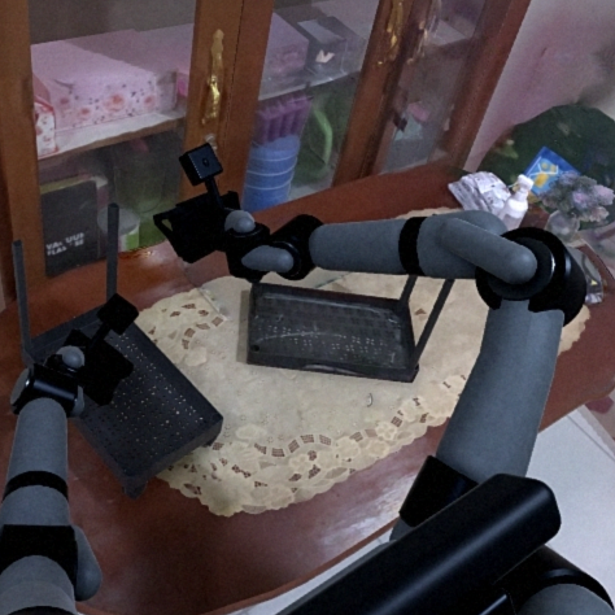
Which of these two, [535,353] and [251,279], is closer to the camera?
[535,353]

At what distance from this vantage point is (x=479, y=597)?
0.387 m

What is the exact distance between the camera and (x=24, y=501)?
0.730m

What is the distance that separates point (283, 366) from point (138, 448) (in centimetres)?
29.1

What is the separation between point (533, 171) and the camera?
1.682 meters

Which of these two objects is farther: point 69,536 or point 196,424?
point 196,424

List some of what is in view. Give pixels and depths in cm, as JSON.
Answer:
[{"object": "dark grey tray", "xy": [367, 341], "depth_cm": 133.9}, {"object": "dark grey leg pole", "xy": [17, 261], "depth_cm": 98.6}, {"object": "flower vase", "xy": [583, 205], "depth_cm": 149.7}]

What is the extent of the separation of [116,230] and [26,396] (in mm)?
311

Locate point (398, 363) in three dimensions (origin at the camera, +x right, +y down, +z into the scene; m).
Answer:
(0.155, 0.095, 1.317)

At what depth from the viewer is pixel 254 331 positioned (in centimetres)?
130.6

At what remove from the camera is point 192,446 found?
3.546 ft

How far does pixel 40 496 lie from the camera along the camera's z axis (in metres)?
0.738

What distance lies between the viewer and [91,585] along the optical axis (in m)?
0.662

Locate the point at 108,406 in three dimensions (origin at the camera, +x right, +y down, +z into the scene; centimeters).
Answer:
(-28.9, 14.4, 110.8)

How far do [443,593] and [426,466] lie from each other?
0.327 metres

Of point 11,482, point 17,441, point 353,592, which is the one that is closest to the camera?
point 353,592

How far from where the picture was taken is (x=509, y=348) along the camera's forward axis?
0.692 meters

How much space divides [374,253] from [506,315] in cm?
17.0
